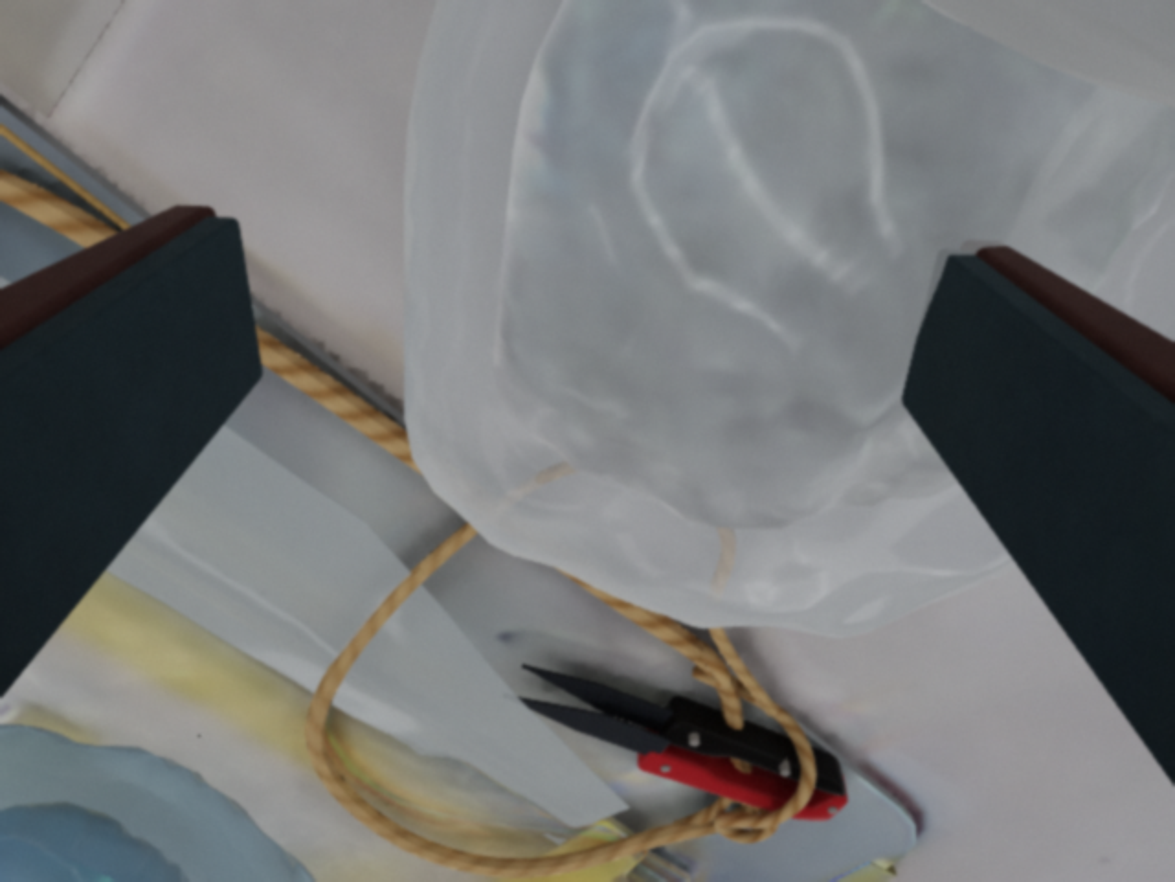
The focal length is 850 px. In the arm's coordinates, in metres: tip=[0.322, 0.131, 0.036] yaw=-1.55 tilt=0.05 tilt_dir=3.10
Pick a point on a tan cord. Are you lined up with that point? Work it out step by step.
Tan cord: pixel (737, 829)
Spot straight below the gripper: (589, 230)
Gap right in the image ~ 0.050 m
Gap up in the image ~ -0.184 m
Image right, in the arm's axes = (cos(yaw), sin(yaw)) = (cos(-1.55), sin(-1.55)) = (0.021, -1.000)
Image up, in the arm's axes = (-sin(yaw), cos(yaw)) = (1.000, 0.021)
Move = gap right * image right + gap up * image up = 0.050 * (0.021, -1.000) + (-0.184) * (1.000, 0.021) = (-0.183, -0.054) m
New position = tip + move = (0.322, 0.131) + (-0.183, -0.054) = (0.139, 0.077) m
Distance to move = sqrt((-0.183)**2 + (-0.054)**2) = 0.191 m
Lined up (within 0.02 m)? 0.191 >= 0.02, so no
